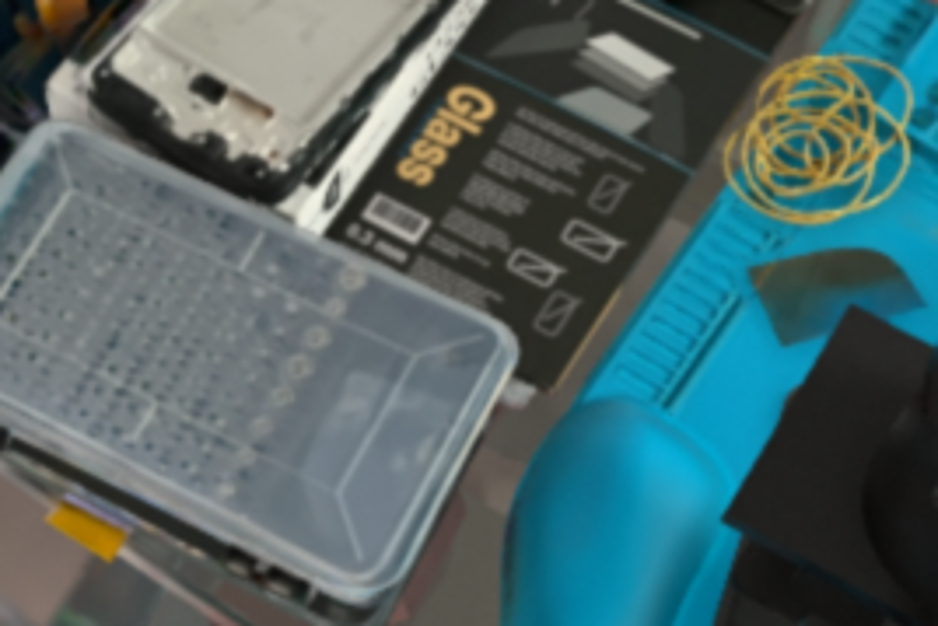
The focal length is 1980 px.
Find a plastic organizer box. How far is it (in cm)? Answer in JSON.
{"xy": [229, 365], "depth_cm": 56.9}
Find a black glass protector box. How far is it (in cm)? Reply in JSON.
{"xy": [628, 64], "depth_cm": 64.9}
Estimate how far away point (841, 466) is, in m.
0.469
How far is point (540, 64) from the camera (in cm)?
65.3
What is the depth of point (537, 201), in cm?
63.3
